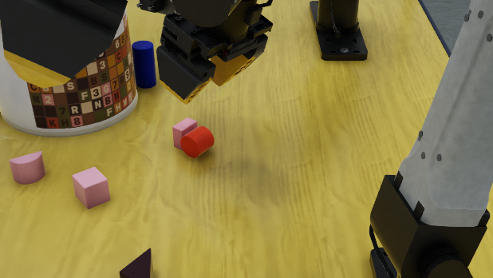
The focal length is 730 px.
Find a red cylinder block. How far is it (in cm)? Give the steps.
Location: (193, 144)
Edge pixels: (183, 150), (211, 132)
Size in pixels = √((211 − 183)² + (150 − 132)²) = 33 px
Physical size ≈ 3.9 cm
Distance = focal length × physical size / size in pixels = 730 × 3.9 / 33 = 86.3 cm
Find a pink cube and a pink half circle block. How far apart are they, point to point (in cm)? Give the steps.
Pink cube: at (96, 183), depth ≈ 77.3 cm
Pink half circle block: at (30, 172), depth ≈ 80.6 cm
Gap in the image plane ≈ 8.2 cm
Depth gap = 80.6 − 77.3 = 3.3 cm
Distance = √(gap in the image plane² + depth gap²) = √(8.2² + 3.3²) = 8.8 cm
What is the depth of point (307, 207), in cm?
80.3
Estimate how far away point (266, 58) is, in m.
1.080
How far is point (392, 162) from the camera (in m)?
0.878
